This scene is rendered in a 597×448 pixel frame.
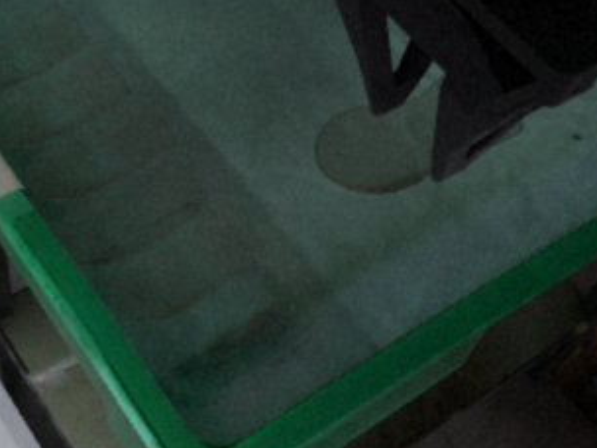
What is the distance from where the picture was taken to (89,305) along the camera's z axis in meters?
0.367

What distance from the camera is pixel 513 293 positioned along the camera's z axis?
408mm

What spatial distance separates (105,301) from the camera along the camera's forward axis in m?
0.457

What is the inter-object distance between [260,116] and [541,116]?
0.167 m

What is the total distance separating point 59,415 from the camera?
0.807m

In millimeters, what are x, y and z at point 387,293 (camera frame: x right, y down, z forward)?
(44, 35, 490)

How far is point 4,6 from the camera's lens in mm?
547

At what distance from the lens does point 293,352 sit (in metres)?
0.461

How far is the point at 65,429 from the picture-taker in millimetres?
803

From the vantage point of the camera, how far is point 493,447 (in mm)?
1021

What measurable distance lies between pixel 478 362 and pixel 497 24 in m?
0.686

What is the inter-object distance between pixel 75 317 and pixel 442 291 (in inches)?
8.10

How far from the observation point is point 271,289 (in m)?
0.479

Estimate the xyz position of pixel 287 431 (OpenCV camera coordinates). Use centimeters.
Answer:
(-0.4, 7.5, 35.4)

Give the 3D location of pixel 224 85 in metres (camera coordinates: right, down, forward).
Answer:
(-0.042, -0.079, 0.547)
